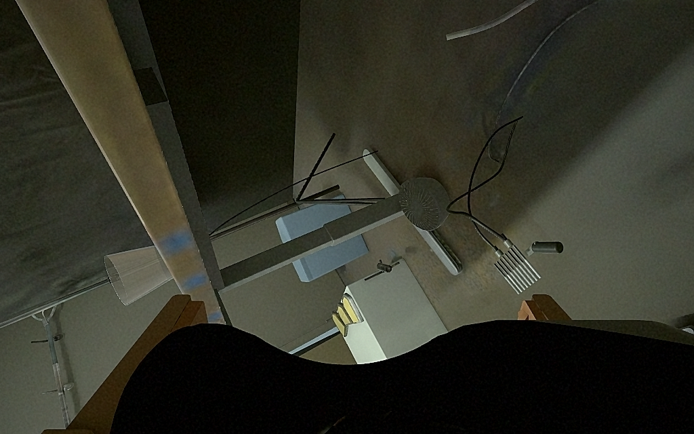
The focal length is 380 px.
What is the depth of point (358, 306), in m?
1.63
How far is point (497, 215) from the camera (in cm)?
116.9
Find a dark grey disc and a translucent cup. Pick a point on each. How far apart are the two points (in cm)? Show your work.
Dark grey disc: at (433, 204), depth: about 130.5 cm
Translucent cup: at (148, 268), depth: about 63.4 cm
Gap in the image plane: about 64.7 cm
Depth gap = 130.5 - 63.4 = 67.1 cm
Straight-line distance = sqrt(gap in the image plane^2 + depth gap^2) = sqrt(64.7^2 + 67.1^2) = 93.2 cm
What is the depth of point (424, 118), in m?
1.30
